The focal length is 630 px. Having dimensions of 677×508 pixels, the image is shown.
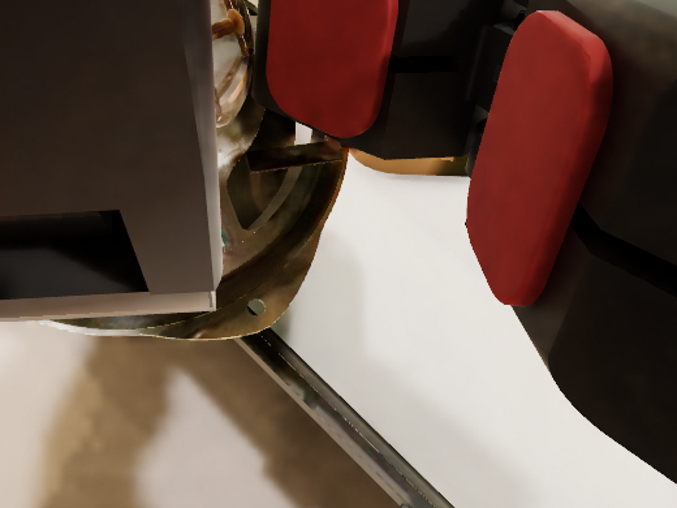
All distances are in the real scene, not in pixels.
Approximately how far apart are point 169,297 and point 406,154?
0.215 ft

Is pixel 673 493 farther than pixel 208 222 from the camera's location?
Yes

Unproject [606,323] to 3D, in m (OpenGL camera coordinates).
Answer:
(0.027, -0.007, -0.073)

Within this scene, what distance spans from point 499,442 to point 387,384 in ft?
0.13

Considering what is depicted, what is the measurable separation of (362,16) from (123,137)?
82 mm

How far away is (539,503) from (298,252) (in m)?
0.12

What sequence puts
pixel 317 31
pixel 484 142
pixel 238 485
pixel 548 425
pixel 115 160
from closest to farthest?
1. pixel 115 160
2. pixel 484 142
3. pixel 317 31
4. pixel 548 425
5. pixel 238 485

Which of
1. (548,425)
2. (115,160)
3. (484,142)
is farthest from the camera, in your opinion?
(548,425)

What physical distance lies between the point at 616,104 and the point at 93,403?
0.807 feet

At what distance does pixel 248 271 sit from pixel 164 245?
97 millimetres

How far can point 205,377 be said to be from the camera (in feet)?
0.91

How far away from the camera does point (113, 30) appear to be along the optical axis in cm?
3.2

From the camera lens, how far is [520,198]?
0.274 feet

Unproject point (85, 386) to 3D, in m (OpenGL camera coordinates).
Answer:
(-0.110, -0.058, -0.262)

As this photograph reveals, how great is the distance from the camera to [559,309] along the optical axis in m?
0.08

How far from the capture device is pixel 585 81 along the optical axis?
0.07 meters

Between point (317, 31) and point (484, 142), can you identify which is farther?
point (317, 31)

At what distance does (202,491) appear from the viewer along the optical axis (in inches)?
10.25

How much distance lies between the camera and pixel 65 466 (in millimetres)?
249

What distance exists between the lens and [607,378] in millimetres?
75

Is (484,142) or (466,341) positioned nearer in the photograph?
(484,142)

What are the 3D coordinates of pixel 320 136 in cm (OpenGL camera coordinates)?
(-0.5, 3.2, -17.0)

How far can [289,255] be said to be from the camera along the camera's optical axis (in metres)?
0.16
